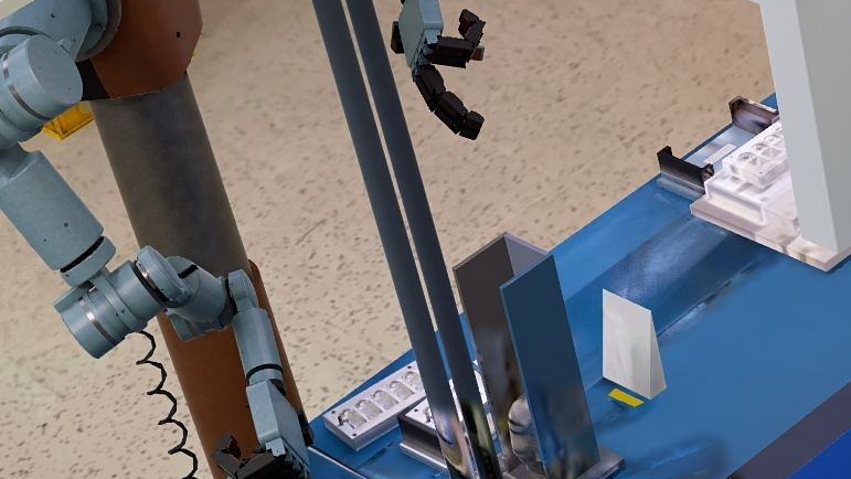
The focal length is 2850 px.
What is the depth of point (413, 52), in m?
4.112
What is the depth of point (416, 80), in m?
4.119
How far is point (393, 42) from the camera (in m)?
4.183
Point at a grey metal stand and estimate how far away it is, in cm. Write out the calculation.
Position in the image: (531, 347)
Opposite edges: (484, 392), (577, 360)
Span in the image = sqrt((577 - 484)**2 + (392 - 360)**2) = 98 px
Actual span ~ 12.5 cm
Distance from the camera = focal length * actual span / span in the image = 2850 * 12.5 / 98 = 363.5 cm
